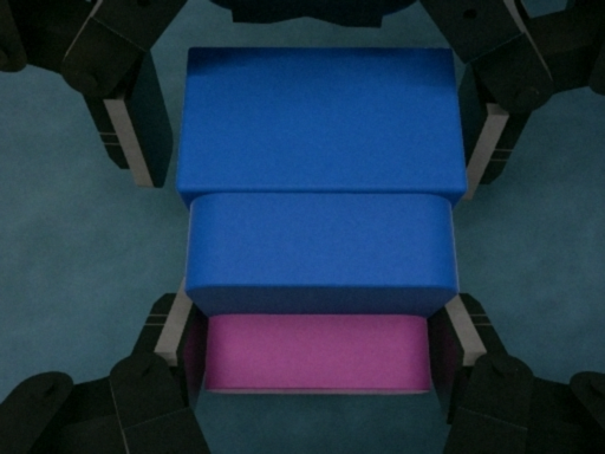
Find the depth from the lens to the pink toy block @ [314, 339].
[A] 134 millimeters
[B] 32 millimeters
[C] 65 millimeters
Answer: [A]
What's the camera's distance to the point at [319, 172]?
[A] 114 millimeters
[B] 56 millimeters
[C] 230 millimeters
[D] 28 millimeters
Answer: [A]
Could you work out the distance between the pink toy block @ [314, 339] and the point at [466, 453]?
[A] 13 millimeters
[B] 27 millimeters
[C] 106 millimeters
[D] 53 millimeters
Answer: [D]
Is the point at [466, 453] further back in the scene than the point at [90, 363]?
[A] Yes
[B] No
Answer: [B]
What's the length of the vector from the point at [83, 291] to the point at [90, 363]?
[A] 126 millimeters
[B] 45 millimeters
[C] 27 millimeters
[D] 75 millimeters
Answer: [C]
